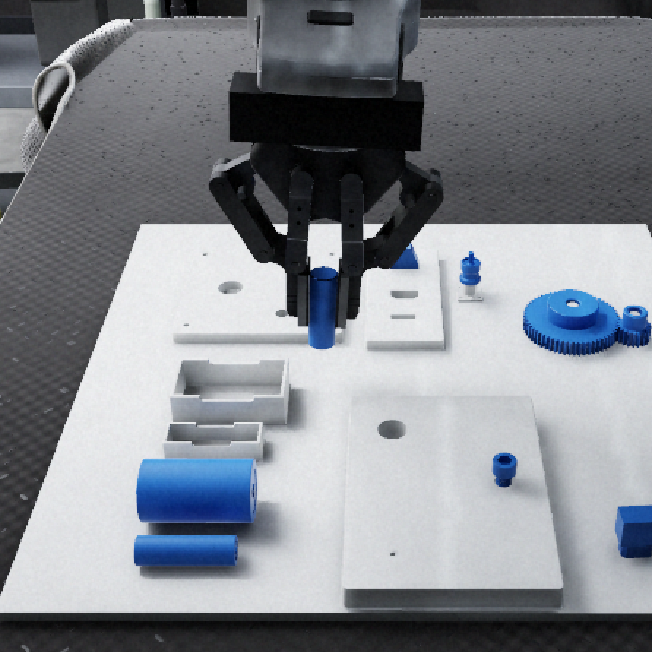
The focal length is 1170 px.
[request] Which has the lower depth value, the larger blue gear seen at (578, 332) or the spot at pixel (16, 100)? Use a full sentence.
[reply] Comparing the larger blue gear seen at (578, 332) with the spot at pixel (16, 100), the nearer to the camera is the larger blue gear seen at (578, 332).
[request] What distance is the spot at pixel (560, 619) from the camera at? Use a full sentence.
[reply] From the lens, the spot at pixel (560, 619) is about 0.563m away.
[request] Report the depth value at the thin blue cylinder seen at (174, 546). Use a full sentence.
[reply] The distance from the camera to the thin blue cylinder seen at (174, 546) is 0.588m.
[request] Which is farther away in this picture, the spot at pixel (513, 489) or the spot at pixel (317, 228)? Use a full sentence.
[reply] From the camera's viewpoint, the farther of the spot at pixel (513, 489) and the spot at pixel (317, 228) is the spot at pixel (317, 228).
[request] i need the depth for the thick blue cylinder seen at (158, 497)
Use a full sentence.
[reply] The image puts the thick blue cylinder seen at (158, 497) at a depth of 0.602m.
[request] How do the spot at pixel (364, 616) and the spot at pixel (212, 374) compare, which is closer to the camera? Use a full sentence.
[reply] From the camera's viewpoint, the closer of the spot at pixel (364, 616) and the spot at pixel (212, 374) is the spot at pixel (364, 616).
